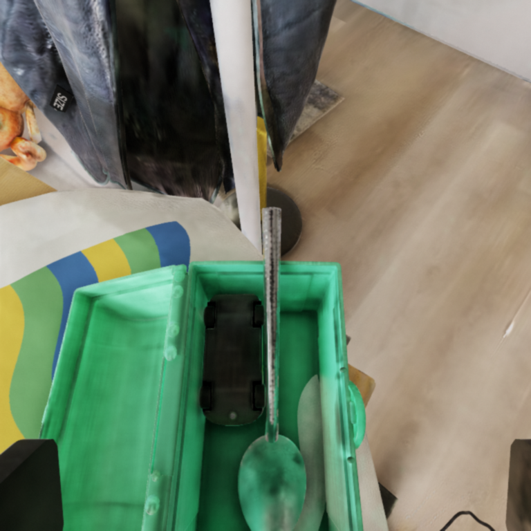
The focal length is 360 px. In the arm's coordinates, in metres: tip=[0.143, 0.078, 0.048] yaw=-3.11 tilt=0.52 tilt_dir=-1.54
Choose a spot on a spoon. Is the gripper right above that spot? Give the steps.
Spoon: at (265, 486)
Where the gripper would land: (272, 437)
Error right in the image ≈ -0.004 m
Error up in the image ≈ -0.023 m
Image right, in the arm's axes = (cos(yaw), sin(yaw)) = (cos(-3.11), sin(-3.11)) = (-1.000, -0.032)
Image up, in the arm's axes = (-sin(yaw), cos(yaw)) = (0.032, -1.000)
Move = error right × image right + error up × image up = -0.004 × (-1.000, -0.032) + (-0.023) × (0.032, -1.000) = (0.003, 0.023) m
Target = tip + move = (0.143, 0.078) + (0.003, 0.023) = (0.146, 0.101) m
Distance to move = √(0.003² + 0.023²) = 0.023 m
Lined up (within 0.02 m)? 0.023 ≥ 0.02, so no
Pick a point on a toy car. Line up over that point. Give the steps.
Toy car: at (243, 334)
Where the gripper would land: (272, 437)
Error right in the image ≈ -0.015 m
Error up in the image ≈ 0.051 m
Image right, in the arm's axes = (cos(yaw), sin(yaw)) = (cos(-3.11), sin(-3.11)) = (-1.000, -0.032)
Image up, in the arm's axes = (-sin(yaw), cos(yaw)) = (0.032, -1.000)
Move = error right × image right + error up × image up = -0.015 × (-1.000, -0.032) + 0.051 × (0.032, -1.000) = (0.017, -0.051) m
Target = tip + move = (0.143, 0.078) + (0.017, -0.051) = (0.160, 0.027) m
Distance to move = √(0.017² + (-0.051)²) = 0.054 m
Lined up already (within 0.02 m)? 0.054 ≥ 0.02, so no
